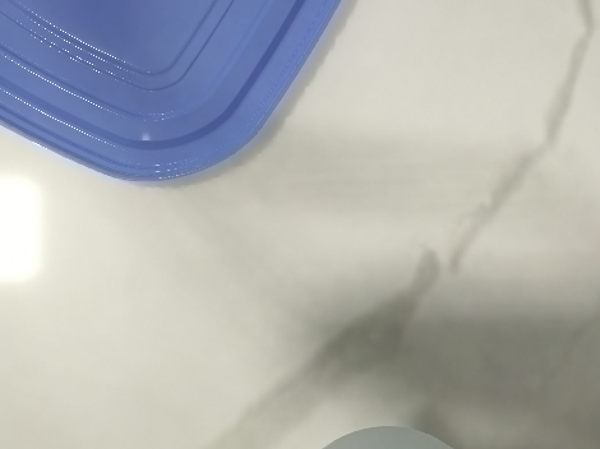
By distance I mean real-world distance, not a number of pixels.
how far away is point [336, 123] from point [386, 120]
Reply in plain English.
Roughly 1.6 centimetres.
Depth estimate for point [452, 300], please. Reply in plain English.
I'd say 23.5 centimetres.
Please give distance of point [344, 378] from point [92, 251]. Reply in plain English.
The distance is about 8.4 centimetres.
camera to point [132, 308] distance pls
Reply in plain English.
About 23.1 centimetres.
